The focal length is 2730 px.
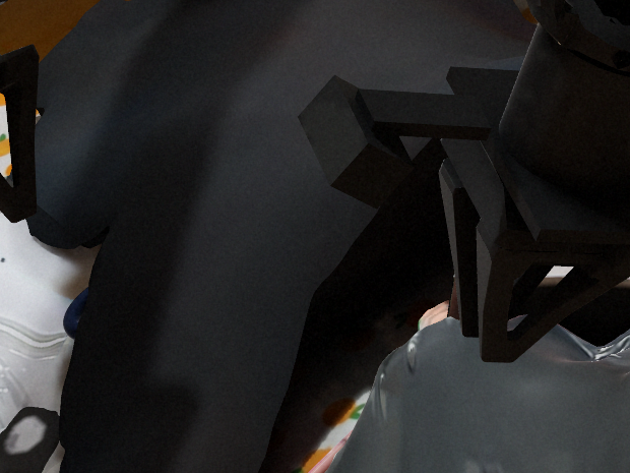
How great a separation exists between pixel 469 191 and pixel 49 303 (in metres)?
0.465

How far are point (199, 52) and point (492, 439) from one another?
16.23 inches

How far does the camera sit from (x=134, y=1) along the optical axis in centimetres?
160.6

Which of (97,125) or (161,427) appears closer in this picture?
(161,427)

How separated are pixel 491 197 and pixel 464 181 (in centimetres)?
2.0

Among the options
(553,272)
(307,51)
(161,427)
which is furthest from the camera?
(307,51)

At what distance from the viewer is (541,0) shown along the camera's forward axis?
0.986 meters

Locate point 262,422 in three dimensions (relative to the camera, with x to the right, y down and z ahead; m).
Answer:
(-0.025, 0.089, 1.307)

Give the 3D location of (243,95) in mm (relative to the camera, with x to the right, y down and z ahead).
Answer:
(-37, -74, 1423)

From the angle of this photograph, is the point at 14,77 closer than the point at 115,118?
Yes

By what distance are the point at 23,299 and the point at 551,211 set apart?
1.732 ft

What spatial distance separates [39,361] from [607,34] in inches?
21.11

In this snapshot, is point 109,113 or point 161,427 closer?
point 161,427

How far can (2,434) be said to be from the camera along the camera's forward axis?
1.416 m

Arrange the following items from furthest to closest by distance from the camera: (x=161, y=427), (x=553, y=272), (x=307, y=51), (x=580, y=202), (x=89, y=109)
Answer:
(x=89, y=109) → (x=307, y=51) → (x=161, y=427) → (x=553, y=272) → (x=580, y=202)

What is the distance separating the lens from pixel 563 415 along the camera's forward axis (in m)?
1.154

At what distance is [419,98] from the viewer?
1.018 meters

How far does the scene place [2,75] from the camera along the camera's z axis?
1.267 meters

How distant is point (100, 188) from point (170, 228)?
91mm

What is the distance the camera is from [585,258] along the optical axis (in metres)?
1.045

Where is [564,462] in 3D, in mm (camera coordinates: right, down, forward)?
(105, 95, 1145)

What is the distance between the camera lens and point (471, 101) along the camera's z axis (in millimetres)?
1027

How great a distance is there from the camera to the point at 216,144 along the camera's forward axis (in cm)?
140.1
